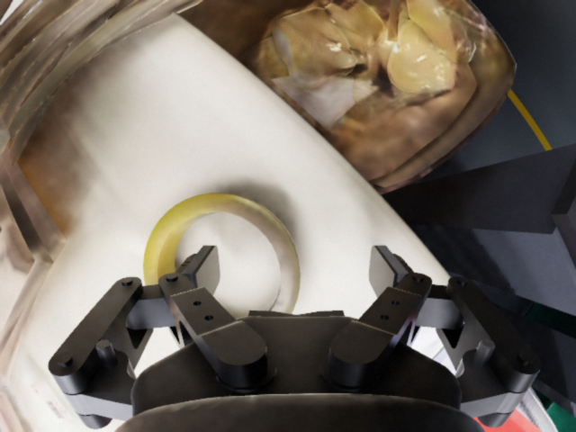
What's the range from the camera to the yellow tape roll at <165, 258>?
(1) 16 cm (2) 7 cm
(1) 16 cm
What's the range from the camera to the point at <33, 106>?
(1) 27 cm (2) 19 cm (3) 14 cm
(3) 14 cm
What's the range from the camera to the point at <246, 205>?
(1) 15 cm (2) 23 cm
(1) 15 cm
What's the range from the camera to the point at <37, 250>?
(1) 12 cm (2) 25 cm
(1) 12 cm
What's the range from the camera to the point at <332, 48>?
(1) 78 cm (2) 47 cm
(2) 47 cm
What's the range from the camera to the point at <287, 74>?
(1) 54 cm (2) 82 cm (3) 35 cm
(1) 54 cm
What depth does the camera see the point at <528, 208> at?
(1) 13 cm (2) 22 cm
(2) 22 cm
